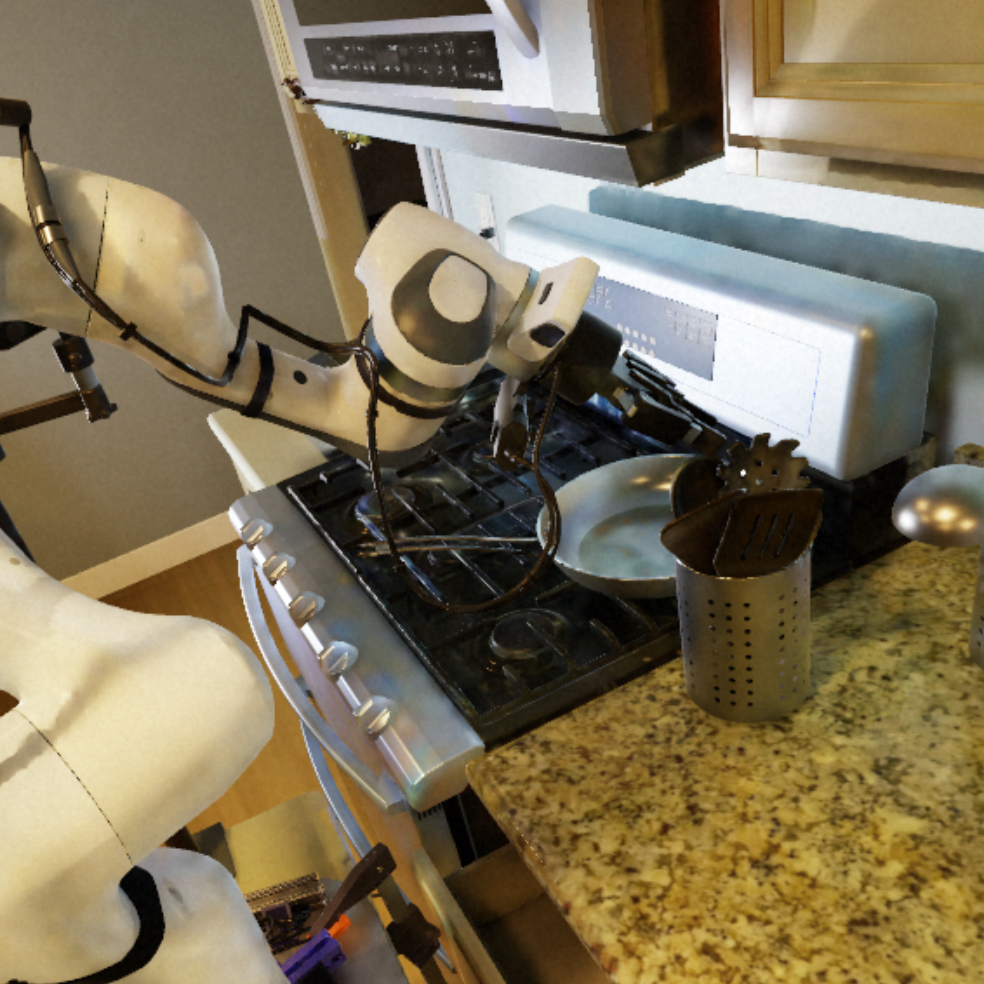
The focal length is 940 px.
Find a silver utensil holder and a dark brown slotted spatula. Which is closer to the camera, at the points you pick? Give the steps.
Silver utensil holder: at (783, 656), depth ≈ 86.6 cm
Dark brown slotted spatula: at (800, 505), depth ≈ 74.5 cm
Comparison: 74.5 < 86.6
Answer: dark brown slotted spatula
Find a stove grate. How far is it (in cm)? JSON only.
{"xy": [531, 624], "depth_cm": 108.3}
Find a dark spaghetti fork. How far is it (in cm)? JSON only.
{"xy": [767, 458], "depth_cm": 87.3}
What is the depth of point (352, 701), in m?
1.089
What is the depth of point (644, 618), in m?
1.047
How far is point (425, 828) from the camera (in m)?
1.019
